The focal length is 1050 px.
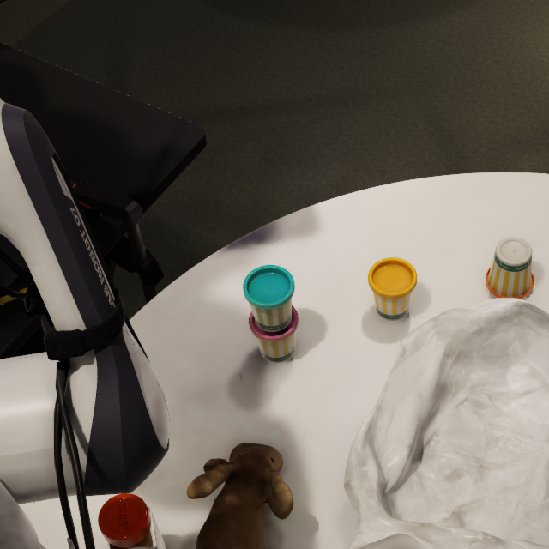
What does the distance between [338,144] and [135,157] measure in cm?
112.2

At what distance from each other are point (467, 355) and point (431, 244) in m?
0.19

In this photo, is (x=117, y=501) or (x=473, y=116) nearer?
(x=117, y=501)

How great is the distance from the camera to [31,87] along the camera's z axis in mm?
1352

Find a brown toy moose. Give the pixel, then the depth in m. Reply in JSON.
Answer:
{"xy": [226, 529], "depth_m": 0.924}

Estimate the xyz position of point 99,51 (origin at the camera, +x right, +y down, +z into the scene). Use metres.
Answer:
(-0.428, -0.549, 2.584)

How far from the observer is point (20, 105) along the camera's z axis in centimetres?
133.1

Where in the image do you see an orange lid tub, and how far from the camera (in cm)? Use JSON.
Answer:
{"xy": [392, 306], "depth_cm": 110.7}

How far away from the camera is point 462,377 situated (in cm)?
103.8

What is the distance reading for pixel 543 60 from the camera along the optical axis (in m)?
2.44

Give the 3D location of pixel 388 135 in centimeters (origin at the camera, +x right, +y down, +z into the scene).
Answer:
(25.1, -30.7, 232.9)

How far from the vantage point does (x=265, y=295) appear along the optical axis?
1036 millimetres

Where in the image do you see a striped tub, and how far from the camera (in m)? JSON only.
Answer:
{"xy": [516, 280], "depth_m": 1.114}

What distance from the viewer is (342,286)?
1168 mm

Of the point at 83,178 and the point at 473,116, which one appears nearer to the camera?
the point at 83,178

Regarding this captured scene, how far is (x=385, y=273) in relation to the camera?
111.2cm

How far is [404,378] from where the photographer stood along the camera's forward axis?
3.284 feet

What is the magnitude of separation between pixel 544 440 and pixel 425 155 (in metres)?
1.34

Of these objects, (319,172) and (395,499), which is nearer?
(395,499)

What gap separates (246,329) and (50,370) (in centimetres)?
49.5
